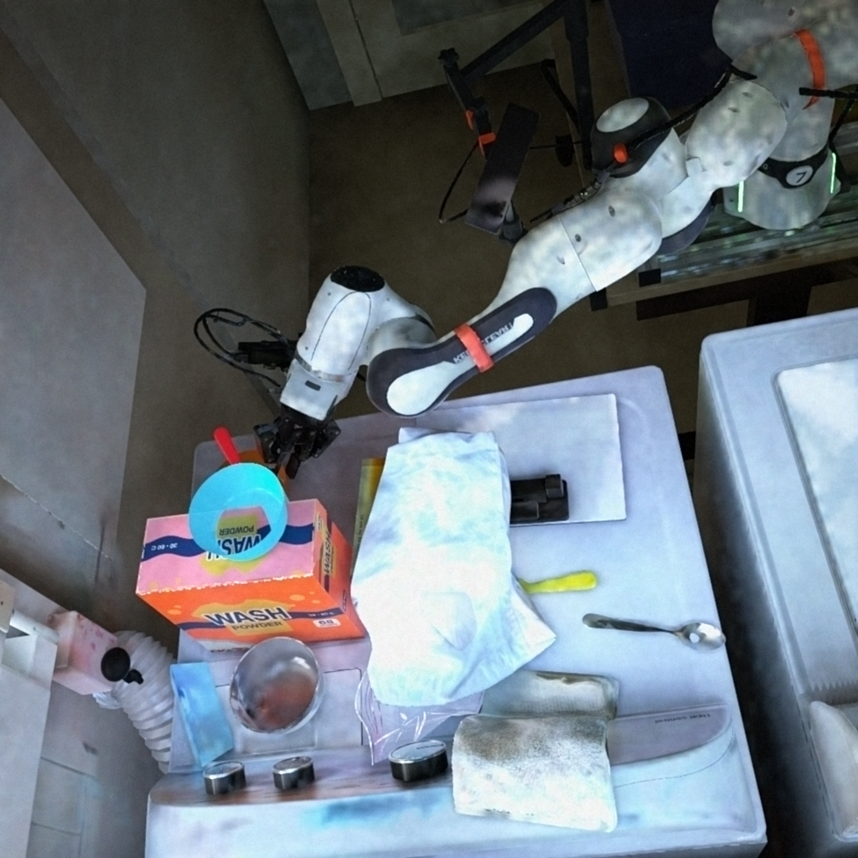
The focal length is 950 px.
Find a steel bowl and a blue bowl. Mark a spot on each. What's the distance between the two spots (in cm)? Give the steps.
Steel bowl: pixel (283, 693), depth ≈ 125.6 cm
Blue bowl: pixel (224, 492), depth ≈ 116.0 cm
Offset in the image plane ≈ 27.9 cm
Depth offset = 125.6 - 116.0 = 9.6 cm
Distance = √(offset in the image plane² + depth offset²) = √(27.9² + 9.6²) = 29.5 cm
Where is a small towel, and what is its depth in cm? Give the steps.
Pixel: (504, 757)
Opposite edges: (453, 742), (608, 753)
Size in the image = √((608 - 453)² + (753 - 742)²) = 155 px
Real size ≈ 16.4 cm
Depth = focal length · real size / size in the image = 950 · 16.4 / 155 = 100.5 cm
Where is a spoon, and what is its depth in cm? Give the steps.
Pixel: (715, 639)
Opposite edges: (585, 614), (724, 642)
Size in the image = √((724 - 585)² + (642 - 614)²) = 142 px
Real size ≈ 17.3 cm
Depth = focal length · real size / size in the image = 950 · 17.3 / 142 = 115.7 cm
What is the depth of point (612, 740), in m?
1.054
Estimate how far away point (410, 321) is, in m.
1.234
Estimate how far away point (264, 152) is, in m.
2.640
